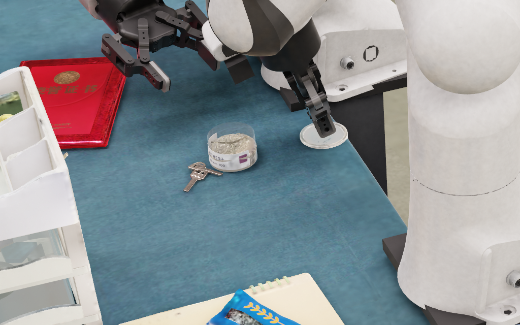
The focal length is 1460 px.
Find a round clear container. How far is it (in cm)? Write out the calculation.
Location: (242, 164)
Endpoints: (208, 150), (255, 143)
Size in pixels = sqrt((255 - 208)^2 + (150 - 143)^2) = 48 px
Real size: about 5.8 cm
Depth = focal length * real size / size in pixels = 1460 * 5.8 / 48 = 176.4 cm
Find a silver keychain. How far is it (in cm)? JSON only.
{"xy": [204, 170], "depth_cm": 176.8}
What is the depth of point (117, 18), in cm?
182.2
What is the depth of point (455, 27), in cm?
123.8
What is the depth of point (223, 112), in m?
1.88
